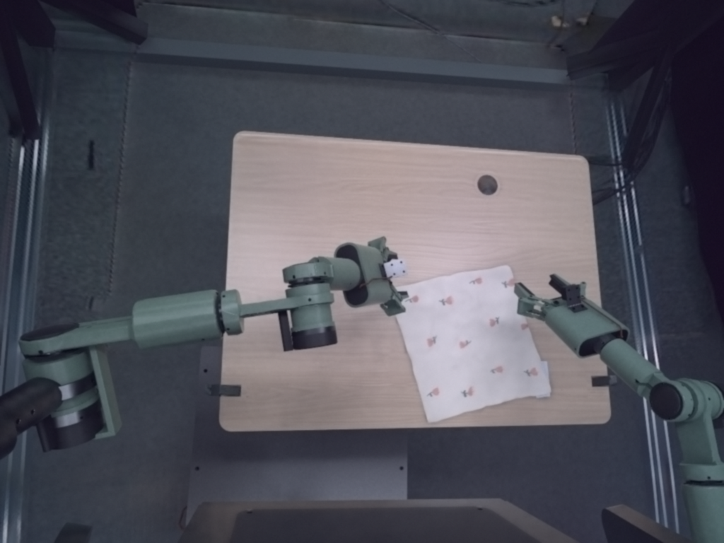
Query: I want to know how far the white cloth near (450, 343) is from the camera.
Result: 103.5 cm
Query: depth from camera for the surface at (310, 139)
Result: 107.2 cm
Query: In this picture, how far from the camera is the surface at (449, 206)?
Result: 109.7 cm
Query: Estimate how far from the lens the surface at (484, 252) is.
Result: 109.0 cm
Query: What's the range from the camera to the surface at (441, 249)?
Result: 107.5 cm
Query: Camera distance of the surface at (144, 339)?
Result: 58.5 cm
